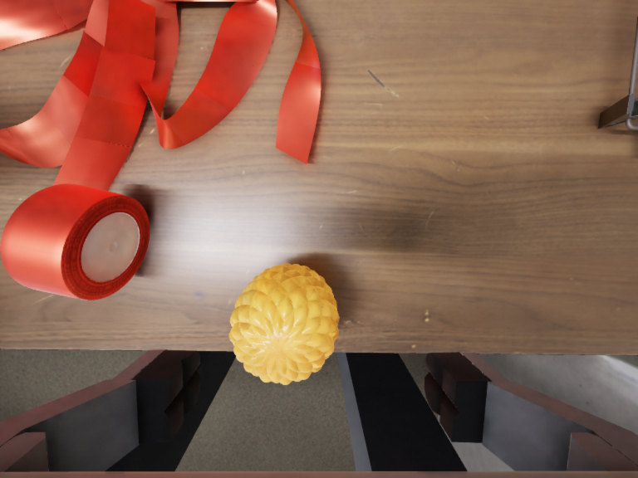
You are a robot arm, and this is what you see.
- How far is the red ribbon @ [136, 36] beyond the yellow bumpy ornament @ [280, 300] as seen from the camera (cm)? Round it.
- 3 centimetres
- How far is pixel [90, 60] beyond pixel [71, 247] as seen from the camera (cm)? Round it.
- 4 centimetres
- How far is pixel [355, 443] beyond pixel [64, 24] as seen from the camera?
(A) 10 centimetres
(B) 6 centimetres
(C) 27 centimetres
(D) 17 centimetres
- C
